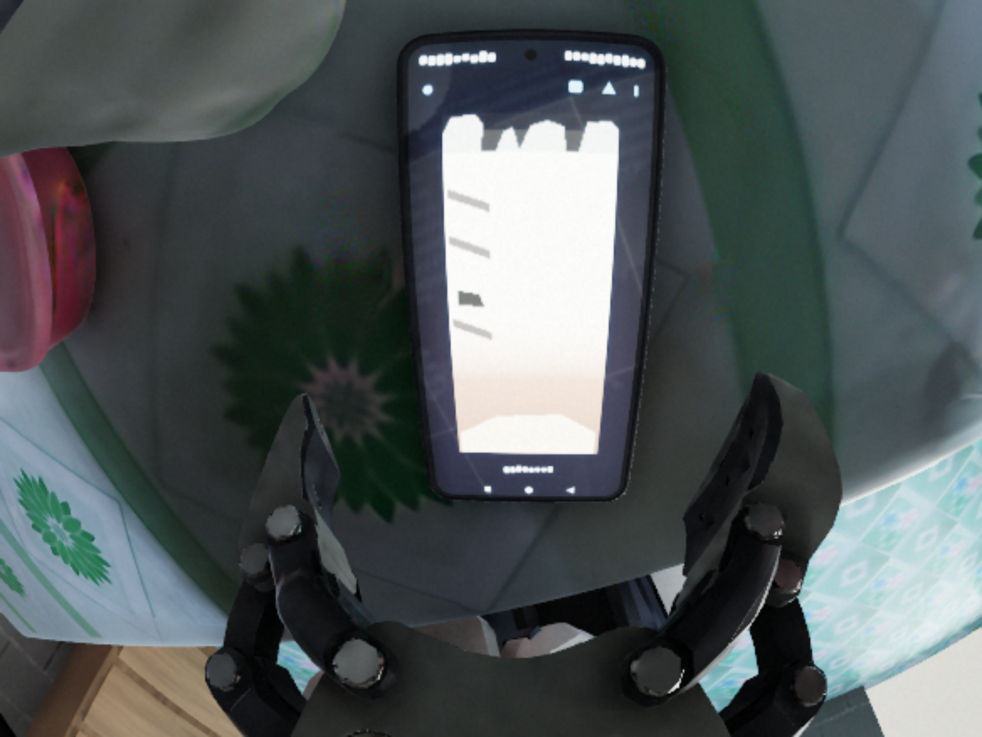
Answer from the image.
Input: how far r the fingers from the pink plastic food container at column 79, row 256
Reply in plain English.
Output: It's 19.3 centimeters.
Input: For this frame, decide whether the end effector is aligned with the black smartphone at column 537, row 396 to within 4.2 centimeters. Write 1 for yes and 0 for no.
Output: 1
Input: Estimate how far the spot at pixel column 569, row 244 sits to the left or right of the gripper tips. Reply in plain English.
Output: Should be 1.4 centimeters to the right.
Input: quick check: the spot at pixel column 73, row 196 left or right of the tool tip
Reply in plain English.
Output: The spot at pixel column 73, row 196? left.
